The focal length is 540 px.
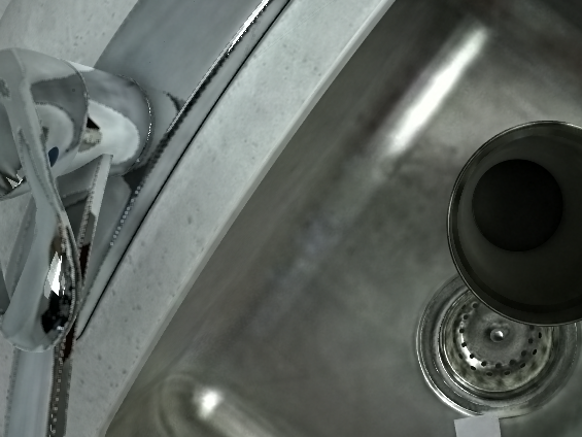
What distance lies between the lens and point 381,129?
0.35 m

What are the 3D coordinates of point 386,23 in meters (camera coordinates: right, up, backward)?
(0.046, 0.100, -0.259)

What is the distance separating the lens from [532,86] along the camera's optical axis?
32.8 cm

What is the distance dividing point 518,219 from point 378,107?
11.7cm

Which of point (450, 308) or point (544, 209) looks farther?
point (450, 308)

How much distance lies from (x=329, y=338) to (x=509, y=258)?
0.14 m

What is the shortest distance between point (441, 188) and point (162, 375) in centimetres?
23.1

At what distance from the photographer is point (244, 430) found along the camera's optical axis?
1.316 feet

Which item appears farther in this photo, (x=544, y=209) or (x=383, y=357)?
(x=383, y=357)

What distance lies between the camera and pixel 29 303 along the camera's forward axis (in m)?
0.09

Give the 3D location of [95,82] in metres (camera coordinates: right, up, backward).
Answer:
(-0.073, 0.050, -0.187)

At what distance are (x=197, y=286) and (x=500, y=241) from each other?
0.634ft

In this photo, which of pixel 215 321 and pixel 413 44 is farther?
pixel 215 321

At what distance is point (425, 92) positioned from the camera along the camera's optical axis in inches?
13.61

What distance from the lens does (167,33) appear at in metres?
0.22

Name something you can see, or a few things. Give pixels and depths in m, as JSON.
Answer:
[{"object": "tumbler", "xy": [516, 198], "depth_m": 0.327}]

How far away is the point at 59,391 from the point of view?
149 mm

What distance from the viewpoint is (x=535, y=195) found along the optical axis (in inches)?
12.72
